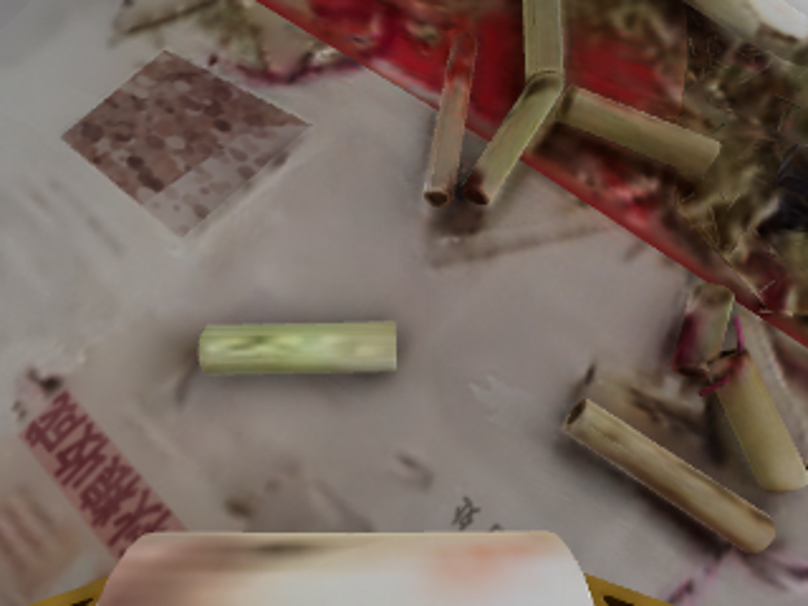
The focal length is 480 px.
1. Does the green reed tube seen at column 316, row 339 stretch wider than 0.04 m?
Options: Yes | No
No
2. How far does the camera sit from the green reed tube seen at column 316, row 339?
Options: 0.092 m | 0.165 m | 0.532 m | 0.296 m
0.165 m
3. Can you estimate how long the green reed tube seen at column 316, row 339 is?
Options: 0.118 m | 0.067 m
0.067 m
